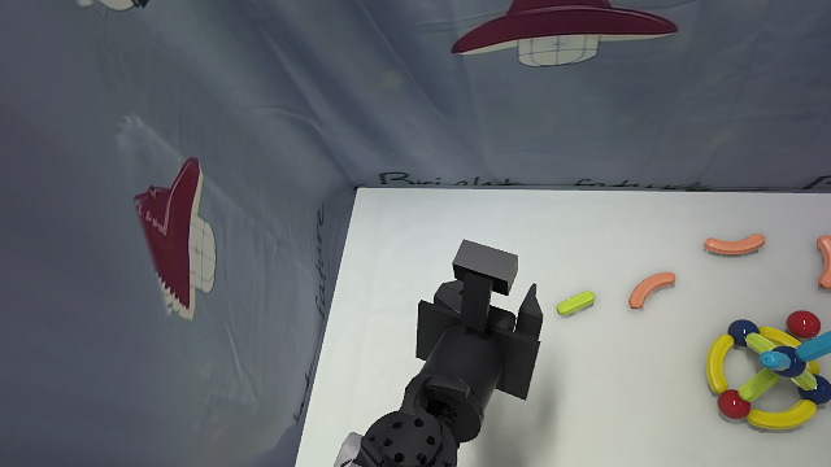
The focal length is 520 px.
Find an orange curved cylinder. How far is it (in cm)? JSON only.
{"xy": [665, 278], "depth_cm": 70.7}
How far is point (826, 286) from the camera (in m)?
0.66
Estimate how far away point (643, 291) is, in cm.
70.6
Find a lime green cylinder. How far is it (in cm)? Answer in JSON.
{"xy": [579, 304], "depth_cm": 71.9}
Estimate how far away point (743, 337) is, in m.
0.64
